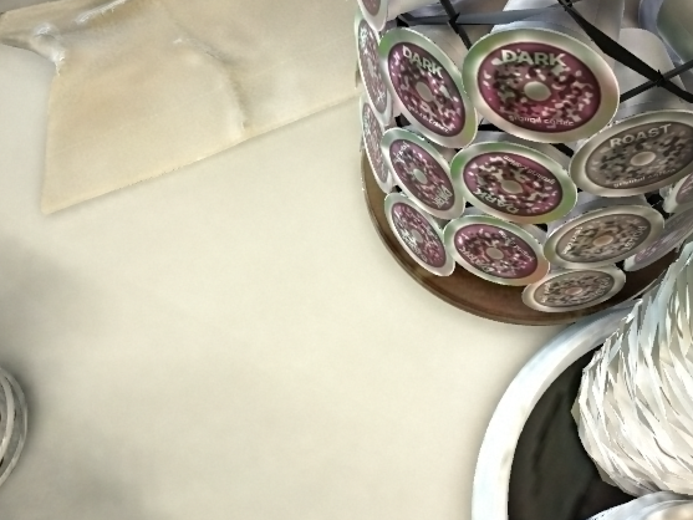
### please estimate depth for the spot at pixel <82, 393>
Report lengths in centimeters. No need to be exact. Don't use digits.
Forty-four centimetres

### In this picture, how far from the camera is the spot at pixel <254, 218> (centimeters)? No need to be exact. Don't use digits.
Forty-eight centimetres

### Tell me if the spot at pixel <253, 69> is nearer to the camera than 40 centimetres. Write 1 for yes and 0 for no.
0

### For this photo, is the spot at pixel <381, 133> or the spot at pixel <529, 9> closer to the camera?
The spot at pixel <529, 9>

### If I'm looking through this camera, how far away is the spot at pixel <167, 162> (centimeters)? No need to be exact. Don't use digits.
Forty-nine centimetres

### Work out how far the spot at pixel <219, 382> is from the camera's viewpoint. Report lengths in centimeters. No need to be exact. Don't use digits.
Forty-four centimetres

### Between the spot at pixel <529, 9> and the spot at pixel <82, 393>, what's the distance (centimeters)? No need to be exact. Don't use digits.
Thirty-two centimetres

